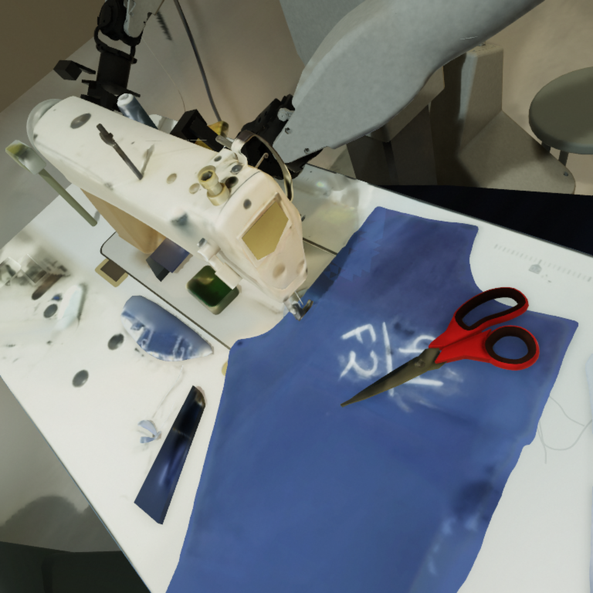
**Question:** I want the one farther from the camera, the point at column 114, row 137 or the point at column 307, row 489. Answer in a sentence.
**Answer:** Of the point at column 114, row 137 and the point at column 307, row 489, the more distant from the viewpoint is the point at column 114, row 137.

**Question:** Tell me which of the point at column 385, row 208 and the cream sewing machine at column 137, row 193 sits nearer to the lens. Answer in a sentence.
**Answer:** In the depth comparison of the point at column 385, row 208 and the cream sewing machine at column 137, row 193, the closer one is the cream sewing machine at column 137, row 193.

**Question:** The point at column 38, row 105 or the point at column 335, row 576, farther from camera? Answer in a sentence.
**Answer:** Of the point at column 38, row 105 and the point at column 335, row 576, the camera is farther from the point at column 38, row 105.

**Question:** How far into the scene is the red scissors at column 478, row 347, counting from the camera? Answer in centimeters. Answer in a sentence.
**Answer:** The image puts the red scissors at column 478, row 347 at a depth of 46.0 cm.

**Question:** Say the depth of the point at column 415, row 316. Answer in centimeters. Answer in a sentence.
**Answer:** Measured from the camera, the point at column 415, row 316 is 51.7 cm away.

**Question:** Work out how far the point at column 371, row 5 is from the camera's viewpoint. Answer in centimeters. Answer in a sentence.
**Answer:** In camera coordinates, the point at column 371, row 5 has a depth of 42.5 cm.

**Question:** dist the point at column 38, row 105 to the cream sewing machine at column 137, row 193? Answer in centimeters. Answer in a sentence.
**Answer:** The actual distance between the point at column 38, row 105 and the cream sewing machine at column 137, row 193 is close to 34.4 cm.

